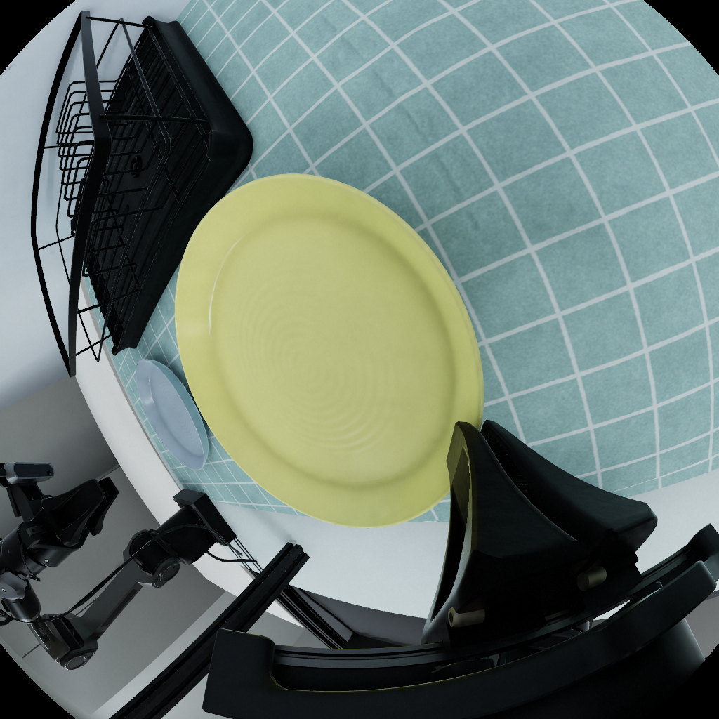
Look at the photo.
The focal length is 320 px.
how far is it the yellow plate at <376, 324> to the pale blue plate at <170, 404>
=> ~425 millimeters
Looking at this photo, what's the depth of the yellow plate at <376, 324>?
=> I'd say 137 millimeters.
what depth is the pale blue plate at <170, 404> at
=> It's about 426 millimeters away.
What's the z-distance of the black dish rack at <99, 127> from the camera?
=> 103 millimeters from the camera.
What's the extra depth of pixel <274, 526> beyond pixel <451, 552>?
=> Roughly 336 millimeters.
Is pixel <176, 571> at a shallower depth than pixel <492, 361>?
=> no
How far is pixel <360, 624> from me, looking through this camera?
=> Pixel <360, 624> sits about 517 millimeters away.
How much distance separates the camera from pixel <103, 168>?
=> Looks like 120 millimeters.
